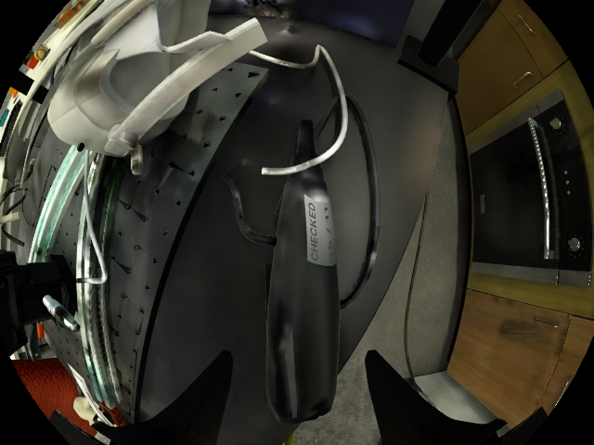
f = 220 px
**Question:** In the photo, does the spot at pixel (141, 175) appear to the left of the hand?
**Answer:** yes

**Question:** By how much should the gripper move forward to bring its tips level with the spot at pixel (279, 317)?
**Answer:** 0.019 m

**Question:** Is the gripper to the left of the spot at pixel (279, 317) in the image?
**Answer:** no

**Question:** Determine whether the spot at pixel (350, 36) is within 0.23 m of the end-effector fingertips.
**Answer:** no

